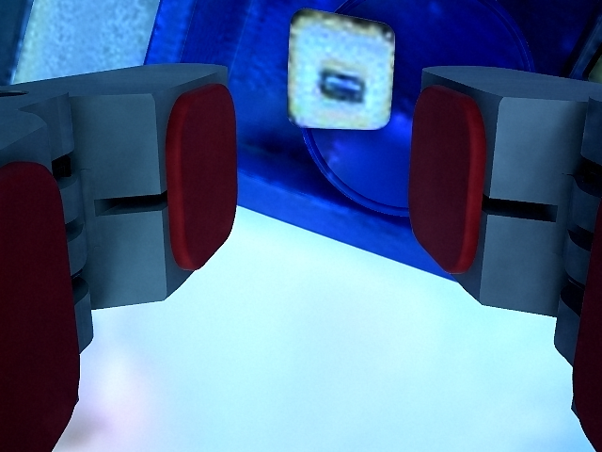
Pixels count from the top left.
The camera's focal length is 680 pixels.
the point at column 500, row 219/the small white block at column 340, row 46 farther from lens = small white block at column 340, row 46
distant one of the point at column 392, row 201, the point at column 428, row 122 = point at column 392, row 201
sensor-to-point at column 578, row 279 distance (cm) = 9
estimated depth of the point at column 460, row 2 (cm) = 18
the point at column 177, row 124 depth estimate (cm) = 11
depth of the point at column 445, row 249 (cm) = 12
